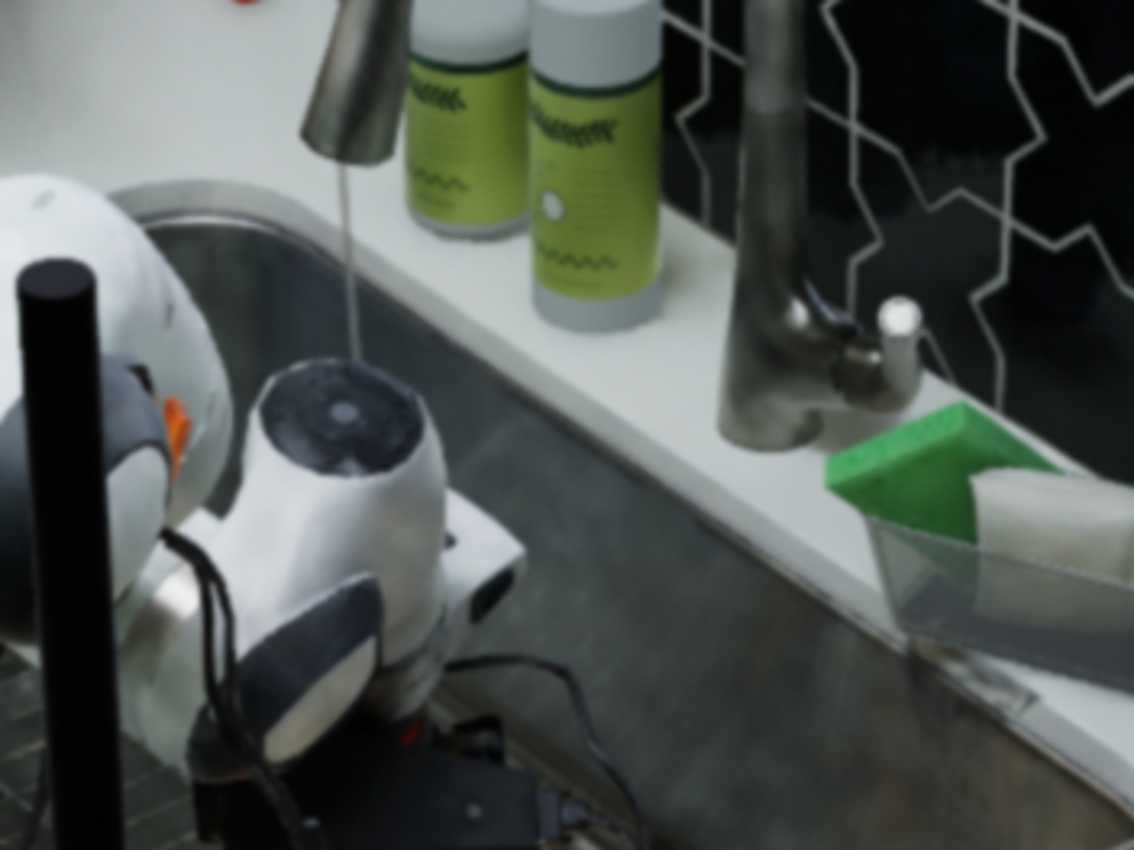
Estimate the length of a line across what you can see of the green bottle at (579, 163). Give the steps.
Physical size ≈ 6.2 cm
Edge pixels: (529, 163), (662, 163)
Apparent size = 662 - 529 = 133 px
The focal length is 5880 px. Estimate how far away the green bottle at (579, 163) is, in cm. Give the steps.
Depth = focal length · physical size / apparent size = 5880 · 6.2 / 133 = 274.1 cm
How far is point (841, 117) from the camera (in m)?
2.728
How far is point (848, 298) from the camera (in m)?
2.777
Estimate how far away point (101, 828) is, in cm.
161.6
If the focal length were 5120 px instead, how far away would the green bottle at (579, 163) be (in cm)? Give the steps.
Depth = focal length · physical size / apparent size = 5120 · 6.2 / 133 = 238.7 cm
